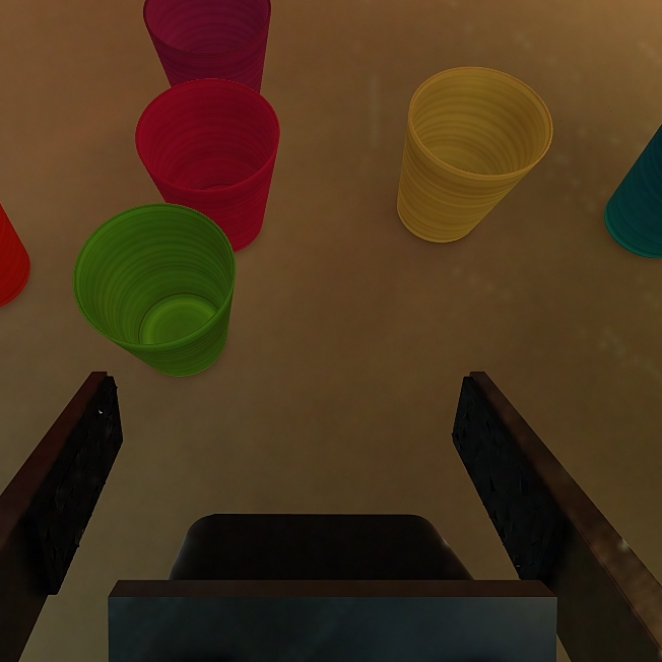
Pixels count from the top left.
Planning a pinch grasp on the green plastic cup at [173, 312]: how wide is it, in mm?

Around 78 mm

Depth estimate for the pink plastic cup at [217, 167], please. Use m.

Around 0.340 m

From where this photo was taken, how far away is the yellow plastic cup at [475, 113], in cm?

Around 31.2 cm

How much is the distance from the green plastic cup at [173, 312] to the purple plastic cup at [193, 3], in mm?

Around 201 mm

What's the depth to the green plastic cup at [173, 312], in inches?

Around 12.7 in

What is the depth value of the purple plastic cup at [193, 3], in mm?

Around 337 mm

